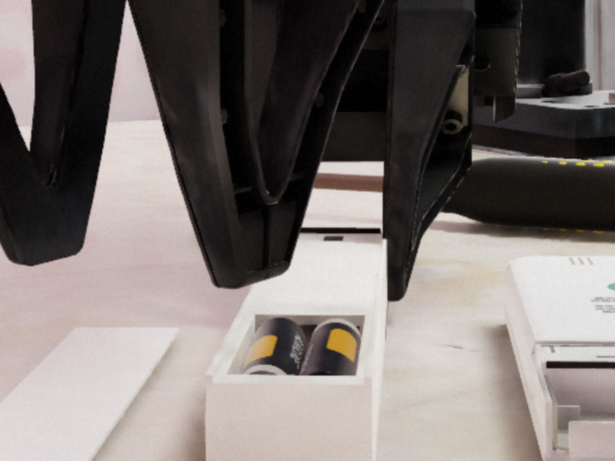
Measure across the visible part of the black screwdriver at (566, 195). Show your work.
Actual size ≈ 2.4 cm
Endpoints: (565, 229), (568, 159)
Size in the image = √((568 − 565)² + (229 − 159)²) = 70 px
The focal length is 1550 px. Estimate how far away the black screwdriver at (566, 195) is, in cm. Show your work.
Depth = focal length × actual size / size in the image = 1550 × 2.4 / 70 = 53.1 cm
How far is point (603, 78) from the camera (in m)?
1.251
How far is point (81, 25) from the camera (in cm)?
28.4
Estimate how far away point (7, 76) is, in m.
1.078
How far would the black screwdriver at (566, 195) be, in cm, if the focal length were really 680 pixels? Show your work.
Depth = focal length × actual size / size in the image = 680 × 2.4 / 70 = 23.3 cm
